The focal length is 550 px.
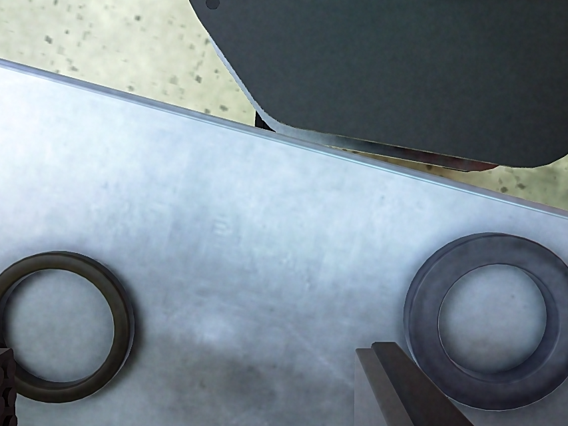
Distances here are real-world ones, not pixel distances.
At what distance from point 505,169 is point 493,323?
85.2cm

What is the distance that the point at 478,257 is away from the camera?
0.125 m

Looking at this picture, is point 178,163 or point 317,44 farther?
point 317,44

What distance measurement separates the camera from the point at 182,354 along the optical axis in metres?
0.134

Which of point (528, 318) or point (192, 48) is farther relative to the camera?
point (192, 48)

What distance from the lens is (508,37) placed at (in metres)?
0.516

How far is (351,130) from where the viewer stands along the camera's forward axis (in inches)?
20.52

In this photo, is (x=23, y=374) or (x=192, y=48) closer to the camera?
(x=23, y=374)

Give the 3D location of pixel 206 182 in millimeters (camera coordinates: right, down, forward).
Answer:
(-18, -7, 131)

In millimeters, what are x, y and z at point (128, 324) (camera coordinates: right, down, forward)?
(-36, 26, 129)

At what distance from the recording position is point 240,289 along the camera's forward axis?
133 mm

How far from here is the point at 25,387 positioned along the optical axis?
0.129 meters

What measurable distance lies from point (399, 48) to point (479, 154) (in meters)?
0.125

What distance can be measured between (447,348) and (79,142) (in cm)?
10.1

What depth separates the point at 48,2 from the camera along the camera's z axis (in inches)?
35.70

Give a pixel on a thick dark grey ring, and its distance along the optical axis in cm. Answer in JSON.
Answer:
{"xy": [563, 287], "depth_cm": 12.5}

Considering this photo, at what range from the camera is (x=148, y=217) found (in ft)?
0.432
